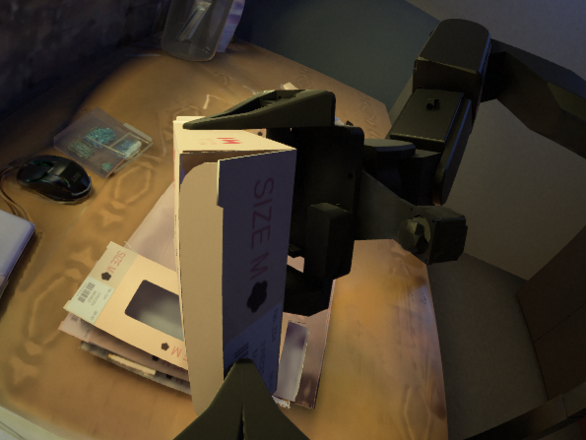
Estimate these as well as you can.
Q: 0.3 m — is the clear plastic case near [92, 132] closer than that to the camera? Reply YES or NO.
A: NO
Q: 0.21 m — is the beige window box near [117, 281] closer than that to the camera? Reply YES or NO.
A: NO
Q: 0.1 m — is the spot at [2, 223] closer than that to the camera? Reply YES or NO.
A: NO
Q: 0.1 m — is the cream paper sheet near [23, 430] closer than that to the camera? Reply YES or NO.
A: NO
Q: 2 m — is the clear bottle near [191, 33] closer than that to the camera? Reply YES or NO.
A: YES
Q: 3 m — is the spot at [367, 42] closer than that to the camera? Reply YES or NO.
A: YES
